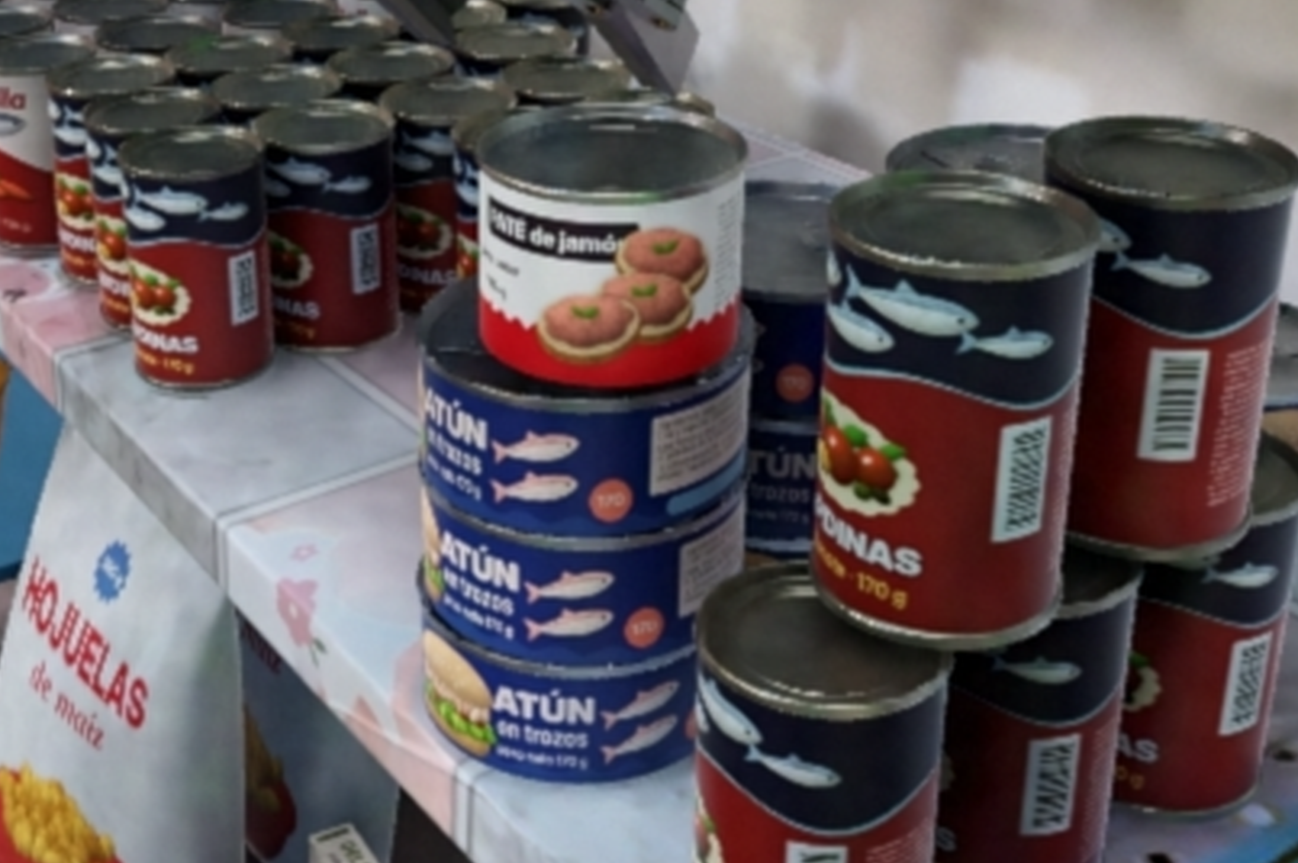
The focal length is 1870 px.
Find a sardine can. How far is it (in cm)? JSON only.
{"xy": [861, 710], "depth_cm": 37.5}
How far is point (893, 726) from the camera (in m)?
0.380
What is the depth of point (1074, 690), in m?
0.416
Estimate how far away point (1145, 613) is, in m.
0.455
